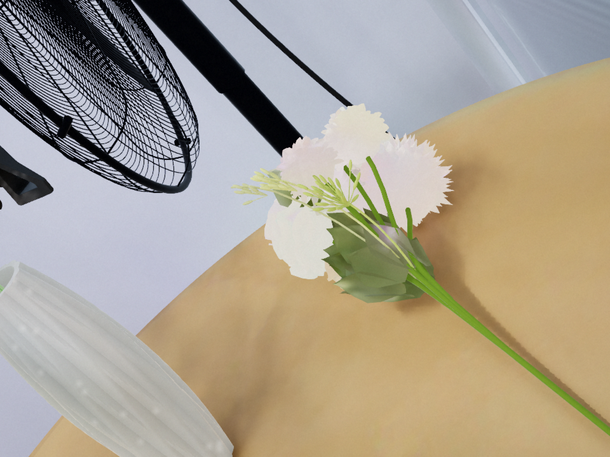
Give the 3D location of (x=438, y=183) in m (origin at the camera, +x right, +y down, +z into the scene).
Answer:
(0.100, -0.034, 0.756)

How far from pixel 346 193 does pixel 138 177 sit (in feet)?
1.546

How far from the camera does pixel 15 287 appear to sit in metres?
0.638

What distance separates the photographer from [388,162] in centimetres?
75.1

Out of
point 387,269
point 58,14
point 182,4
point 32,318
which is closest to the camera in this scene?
point 32,318

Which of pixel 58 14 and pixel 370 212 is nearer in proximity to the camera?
pixel 370 212

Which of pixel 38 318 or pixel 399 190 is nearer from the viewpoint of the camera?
pixel 38 318

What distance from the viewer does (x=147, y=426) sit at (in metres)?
0.684

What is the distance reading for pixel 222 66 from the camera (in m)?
1.397

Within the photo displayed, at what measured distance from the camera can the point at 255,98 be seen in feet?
4.696

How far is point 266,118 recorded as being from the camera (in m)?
1.445

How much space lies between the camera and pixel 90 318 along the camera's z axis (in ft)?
2.197

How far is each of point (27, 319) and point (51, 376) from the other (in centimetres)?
4.4

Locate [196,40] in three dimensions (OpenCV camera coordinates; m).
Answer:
(-0.148, -0.257, 1.373)

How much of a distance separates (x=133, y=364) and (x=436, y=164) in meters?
0.271

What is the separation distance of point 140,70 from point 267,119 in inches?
9.13

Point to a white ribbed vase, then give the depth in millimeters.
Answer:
[23,317], 639 millimeters

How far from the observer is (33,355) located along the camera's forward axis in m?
0.647
